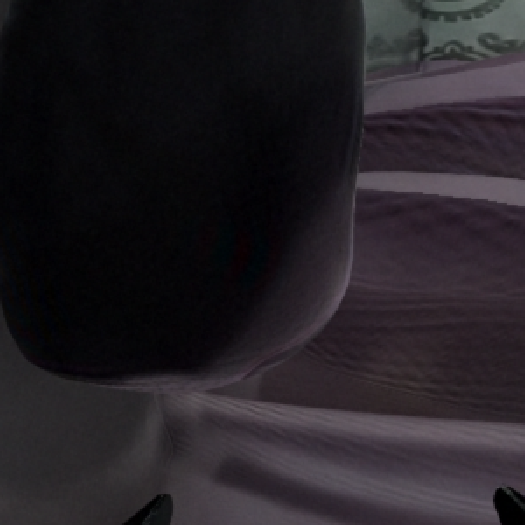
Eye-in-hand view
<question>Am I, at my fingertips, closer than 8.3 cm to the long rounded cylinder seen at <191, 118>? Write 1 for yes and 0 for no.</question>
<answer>0</answer>
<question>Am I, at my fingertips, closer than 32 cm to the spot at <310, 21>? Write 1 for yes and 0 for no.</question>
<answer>1</answer>
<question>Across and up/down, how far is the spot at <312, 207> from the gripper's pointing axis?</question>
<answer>0.7 cm left and 8.1 cm up</answer>
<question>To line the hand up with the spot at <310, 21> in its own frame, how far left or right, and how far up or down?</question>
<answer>0.7 cm left and 14.7 cm up</answer>
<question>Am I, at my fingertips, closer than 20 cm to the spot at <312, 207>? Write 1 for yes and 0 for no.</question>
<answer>1</answer>
